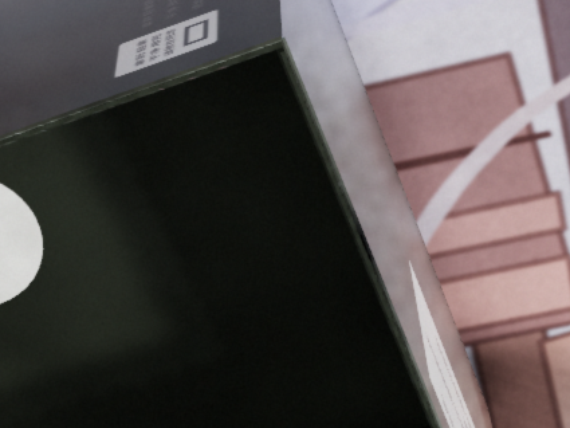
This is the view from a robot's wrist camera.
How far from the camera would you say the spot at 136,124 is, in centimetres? 26.3 centimetres
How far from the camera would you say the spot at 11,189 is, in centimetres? 26.9 centimetres
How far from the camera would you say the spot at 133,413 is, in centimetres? 29.4 centimetres
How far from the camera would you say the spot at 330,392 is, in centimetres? 29.2 centimetres
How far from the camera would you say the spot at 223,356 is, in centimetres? 28.8 centimetres
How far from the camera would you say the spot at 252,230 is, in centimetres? 27.4 centimetres
